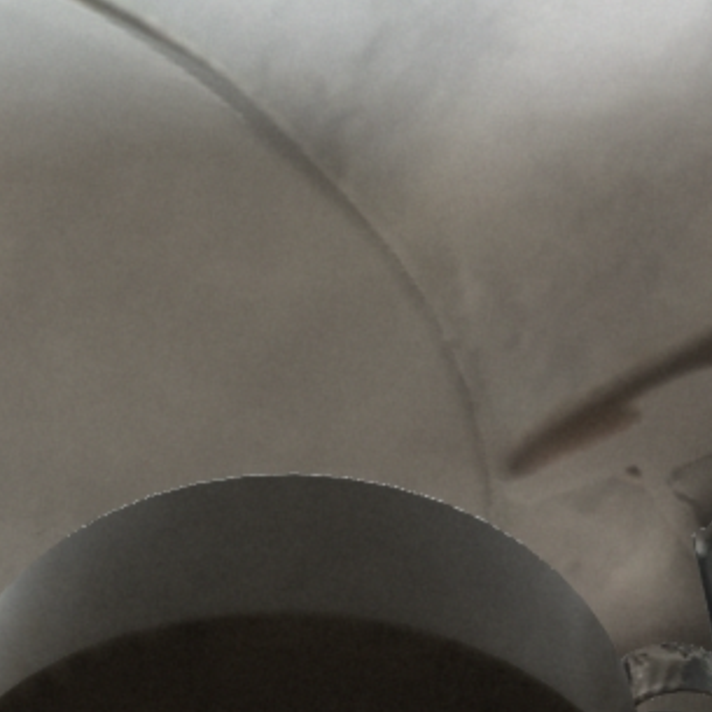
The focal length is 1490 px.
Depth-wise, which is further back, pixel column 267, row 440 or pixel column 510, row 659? pixel column 267, row 440
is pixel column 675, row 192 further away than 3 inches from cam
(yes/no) yes
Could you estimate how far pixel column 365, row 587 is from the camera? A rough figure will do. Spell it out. four inches
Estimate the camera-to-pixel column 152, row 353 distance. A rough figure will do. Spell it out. seven inches
